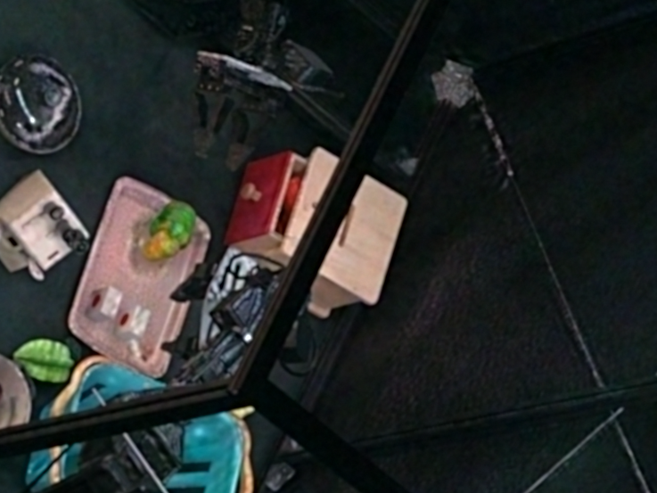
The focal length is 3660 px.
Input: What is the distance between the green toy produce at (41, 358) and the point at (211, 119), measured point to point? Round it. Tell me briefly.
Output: It comes to 1 foot.
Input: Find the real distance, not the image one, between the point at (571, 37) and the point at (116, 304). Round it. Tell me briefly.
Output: About 2 feet.
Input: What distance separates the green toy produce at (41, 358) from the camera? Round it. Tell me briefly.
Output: That's 14 feet.
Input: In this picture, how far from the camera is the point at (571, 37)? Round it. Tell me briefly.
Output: Looks like 15 feet.
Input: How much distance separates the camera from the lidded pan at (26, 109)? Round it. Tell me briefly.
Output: It's 14 feet away.
